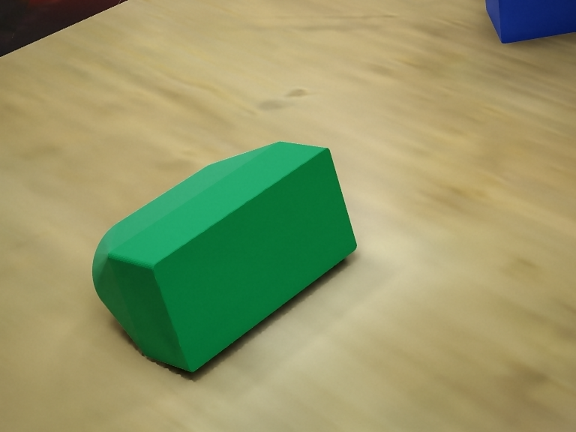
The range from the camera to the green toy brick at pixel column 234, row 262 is 336 millimetres.
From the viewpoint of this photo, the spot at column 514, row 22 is 461 millimetres away.
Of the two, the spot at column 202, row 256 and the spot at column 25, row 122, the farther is the spot at column 25, row 122.
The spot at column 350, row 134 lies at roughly 428 millimetres from the camera.
